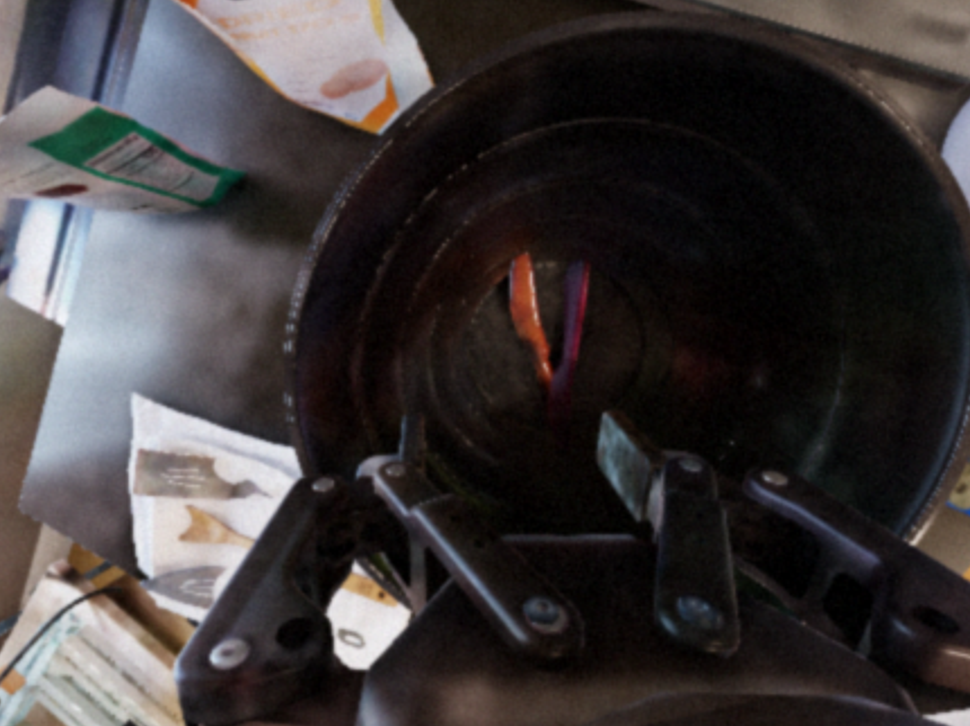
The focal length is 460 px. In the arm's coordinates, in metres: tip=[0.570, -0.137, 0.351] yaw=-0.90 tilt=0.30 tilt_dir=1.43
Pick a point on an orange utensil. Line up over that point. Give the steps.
Orange utensil: at (517, 276)
Where the gripper would land: (517, 359)
Offset right in the picture ≈ -0.001 m
Offset up in the picture ≈ 0.077 m
Picture right, in the arm's axes = (cos(yaw), sin(yaw)) = (cos(-0.90), sin(-0.90)) = (0.622, -0.783)
Picture up, in the arm's axes = (-sin(yaw), cos(yaw)) = (0.783, 0.622)
Move = offset right × picture right + offset up × picture up = -0.001 × (0.622, -0.783) + 0.077 × (0.783, 0.622) = (0.060, 0.049) m
Target = tip + move = (0.570, -0.137) + (0.060, 0.049) = (0.630, -0.088) m
Length of the move = √(0.060² + 0.049²) = 0.077 m
Lined up to begin with (within 0.02 m)? 0.077 ≥ 0.02, so no
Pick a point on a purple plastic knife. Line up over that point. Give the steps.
Purple plastic knife: at (558, 413)
Where the gripper would land: (517, 359)
Offset right in the picture ≈ 0.037 m
Offset up in the picture ≈ -0.046 m
Picture right, in the arm's axes = (cos(yaw), sin(yaw)) = (cos(-0.90), sin(-0.90)) = (0.622, -0.783)
Picture up, in the arm's axes = (-sin(yaw), cos(yaw)) = (0.783, 0.622)
Move = offset right × picture right + offset up × picture up = 0.037 × (0.622, -0.783) + (-0.046) × (0.783, 0.622) = (-0.013, -0.058) m
Target = tip + move = (0.570, -0.137) + (-0.013, -0.058) = (0.557, -0.195) m
Length of the move = √((-0.013)² + (-0.058)²) = 0.059 m
Lined up to begin with (within 0.02 m)? 0.059 ≥ 0.02, so no
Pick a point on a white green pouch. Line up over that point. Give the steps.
White green pouch: at (64, 127)
Where the gripper would land: (517, 359)
Offset right in the picture ≈ -0.311 m
Offset up in the picture ≈ 0.175 m
Picture right, in the arm's axes = (cos(yaw), sin(yaw)) = (cos(-0.90), sin(-0.90)) = (0.622, -0.783)
Picture up, in the arm's axes = (-sin(yaw), cos(yaw)) = (0.783, 0.622)
Move = offset right × picture right + offset up × picture up = -0.311 × (0.622, -0.783) + 0.175 × (0.783, 0.622) = (-0.056, 0.352) m
Target = tip + move = (0.570, -0.137) + (-0.056, 0.352) = (0.514, 0.215) m
Length of the move = √((-0.056)² + 0.352²) = 0.356 m
Lined up to begin with (within 0.02 m)? 0.356 ≥ 0.02, so no
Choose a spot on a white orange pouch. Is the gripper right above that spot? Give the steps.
White orange pouch: at (325, 50)
Where the gripper would land: (517, 359)
Offset right in the picture ≈ -0.151 m
Offset up in the picture ≈ 0.250 m
Picture right, in the arm's axes = (cos(yaw), sin(yaw)) = (cos(-0.90), sin(-0.90)) = (0.622, -0.783)
Picture up, in the arm's axes = (-sin(yaw), cos(yaw)) = (0.783, 0.622)
Move = offset right × picture right + offset up × picture up = -0.151 × (0.622, -0.783) + 0.250 × (0.783, 0.622) = (0.102, 0.274) m
Target = tip + move = (0.570, -0.137) + (0.102, 0.274) = (0.672, 0.137) m
Length of the move = √(0.102² + 0.274²) = 0.292 m
Lined up (within 0.02 m)? 0.292 ≥ 0.02, so no
